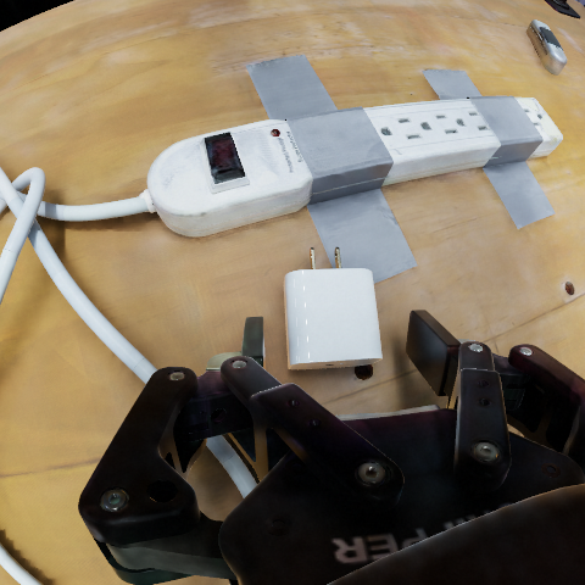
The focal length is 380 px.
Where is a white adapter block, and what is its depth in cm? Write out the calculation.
Location: (317, 306)
Opposite edges: (329, 269), (335, 368)
Apparent size = √((335 - 329)² + (368 - 269)²) = 99 px
Actual size ≈ 4.5 cm
Distance = focal length × actual size / apparent size = 380 × 4.5 / 99 = 17.3 cm
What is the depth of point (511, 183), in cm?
22.7
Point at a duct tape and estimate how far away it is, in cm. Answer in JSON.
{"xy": [363, 211], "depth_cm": 20.9}
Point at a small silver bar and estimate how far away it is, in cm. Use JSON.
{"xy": [549, 51], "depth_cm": 27.2}
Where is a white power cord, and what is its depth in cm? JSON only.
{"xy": [33, 205], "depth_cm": 15.4}
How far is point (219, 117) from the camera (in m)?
0.227
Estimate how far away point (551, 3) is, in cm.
36.3
